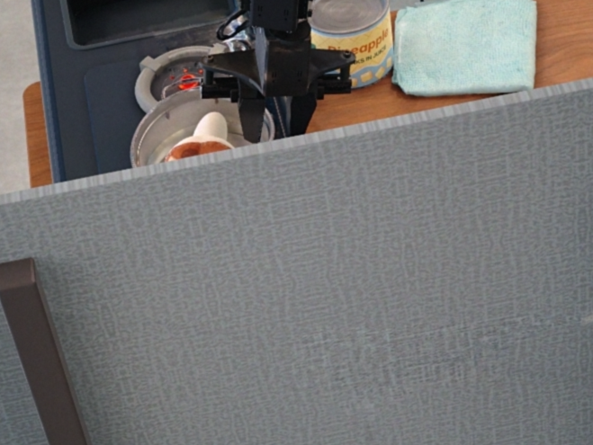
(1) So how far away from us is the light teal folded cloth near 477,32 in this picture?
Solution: 140.2 cm
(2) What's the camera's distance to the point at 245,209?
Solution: 99.3 cm
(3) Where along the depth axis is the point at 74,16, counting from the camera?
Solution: 146.8 cm
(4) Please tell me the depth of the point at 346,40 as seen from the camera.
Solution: 134.8 cm
